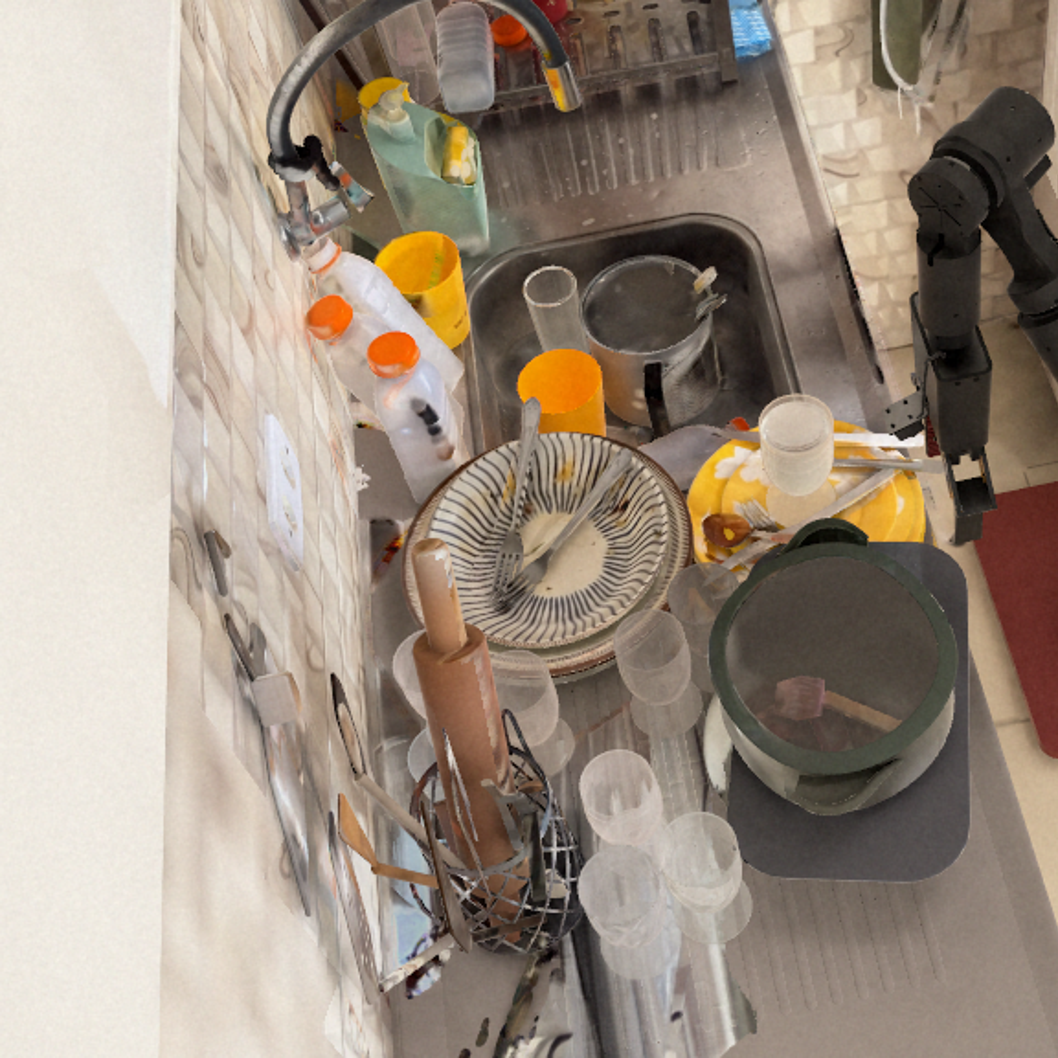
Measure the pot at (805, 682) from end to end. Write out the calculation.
Physical size ≈ 19.6 cm
Endpoints: (749, 741), (914, 576)
Size in pixels = √((914 - 749)² + (741 - 576)²) = 233 px
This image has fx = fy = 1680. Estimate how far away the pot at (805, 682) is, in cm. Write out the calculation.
Depth = focal length · physical size / size in pixels = 1680 · 19.6 / 233 = 141.3 cm
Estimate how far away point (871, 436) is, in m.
1.637
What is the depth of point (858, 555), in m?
1.403
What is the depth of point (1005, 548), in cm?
263.0
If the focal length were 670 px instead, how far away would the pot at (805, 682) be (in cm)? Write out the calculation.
Depth = focal length · physical size / size in pixels = 670 · 19.6 / 233 = 56.4 cm
